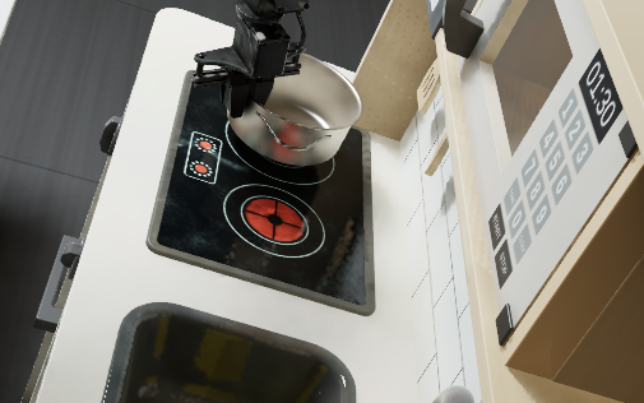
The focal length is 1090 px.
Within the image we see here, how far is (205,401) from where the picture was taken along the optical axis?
2.770 ft

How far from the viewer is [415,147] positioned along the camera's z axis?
1.07m

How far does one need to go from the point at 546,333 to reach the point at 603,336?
25mm

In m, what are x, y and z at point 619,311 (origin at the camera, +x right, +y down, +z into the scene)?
(0.128, 0.048, 0.461)

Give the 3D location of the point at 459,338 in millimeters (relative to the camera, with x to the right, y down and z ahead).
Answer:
(102, 101, 802)

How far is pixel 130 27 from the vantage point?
2.20 metres

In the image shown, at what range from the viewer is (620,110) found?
1.472 feet

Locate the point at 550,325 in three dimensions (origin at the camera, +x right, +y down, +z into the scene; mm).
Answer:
(99, 54, 467)

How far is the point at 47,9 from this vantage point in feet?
7.00

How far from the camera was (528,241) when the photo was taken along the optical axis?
19.61 inches

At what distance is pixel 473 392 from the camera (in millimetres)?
745

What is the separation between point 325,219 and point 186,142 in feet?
0.46

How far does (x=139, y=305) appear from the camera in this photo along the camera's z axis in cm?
81.3

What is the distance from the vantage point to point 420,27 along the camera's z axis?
1.05 metres
